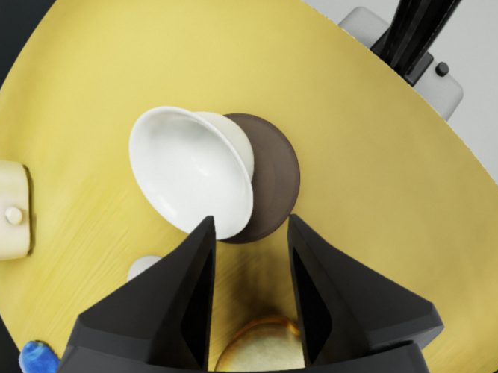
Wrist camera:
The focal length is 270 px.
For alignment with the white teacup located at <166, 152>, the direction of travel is left.
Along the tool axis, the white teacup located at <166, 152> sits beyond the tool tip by 0.071 m.
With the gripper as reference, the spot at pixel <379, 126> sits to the right.
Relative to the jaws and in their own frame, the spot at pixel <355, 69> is 0.083 m right, 0.053 m up and 0.106 m forward.
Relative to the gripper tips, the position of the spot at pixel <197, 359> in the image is lower.
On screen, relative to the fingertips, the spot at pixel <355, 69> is higher.
